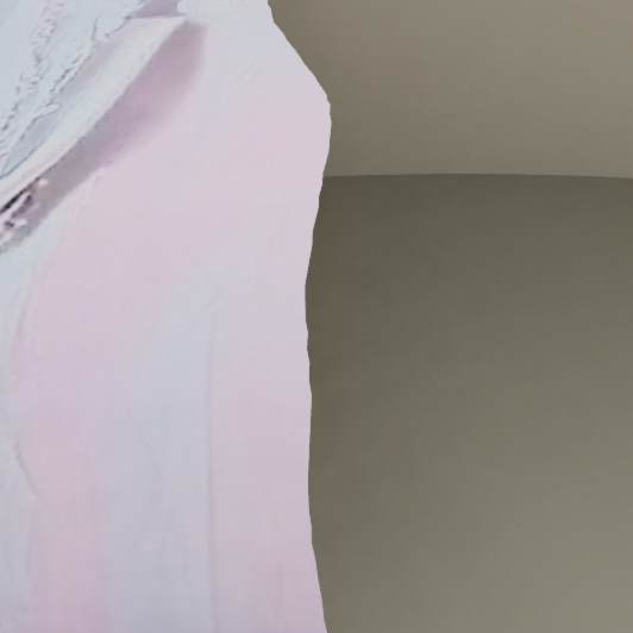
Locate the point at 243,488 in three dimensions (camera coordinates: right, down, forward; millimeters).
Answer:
(-10, 24, 105)

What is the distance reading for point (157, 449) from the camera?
0.358 feet

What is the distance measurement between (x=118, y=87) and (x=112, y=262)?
0.04 m

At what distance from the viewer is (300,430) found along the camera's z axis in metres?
0.11

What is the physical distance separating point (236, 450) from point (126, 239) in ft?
0.14

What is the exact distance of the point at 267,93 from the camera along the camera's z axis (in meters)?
0.14

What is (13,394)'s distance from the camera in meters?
0.12

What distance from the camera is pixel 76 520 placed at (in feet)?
0.34

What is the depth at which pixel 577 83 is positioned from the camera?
182.2cm

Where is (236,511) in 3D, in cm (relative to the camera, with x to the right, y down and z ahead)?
(-1.1, 2.7, 10.4)

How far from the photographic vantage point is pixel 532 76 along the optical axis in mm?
1842

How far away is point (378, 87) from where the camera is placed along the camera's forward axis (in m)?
1.97

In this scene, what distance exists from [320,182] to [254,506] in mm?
57

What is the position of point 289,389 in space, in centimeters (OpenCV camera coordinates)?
(-0.4, 1.1, 11.2)

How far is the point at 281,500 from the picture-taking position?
0.10m
